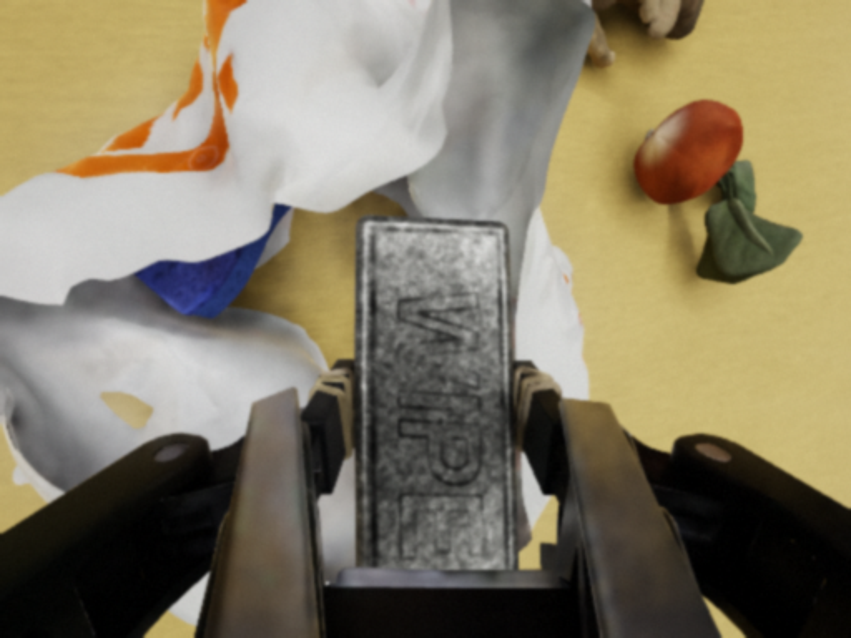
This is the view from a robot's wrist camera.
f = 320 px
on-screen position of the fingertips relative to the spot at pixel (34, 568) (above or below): Above.
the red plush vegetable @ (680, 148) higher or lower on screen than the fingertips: Higher.
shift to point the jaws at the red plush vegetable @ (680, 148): Right by 21.1 centimetres; up by 11.5 centimetres.
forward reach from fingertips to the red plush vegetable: 19.0 centimetres.
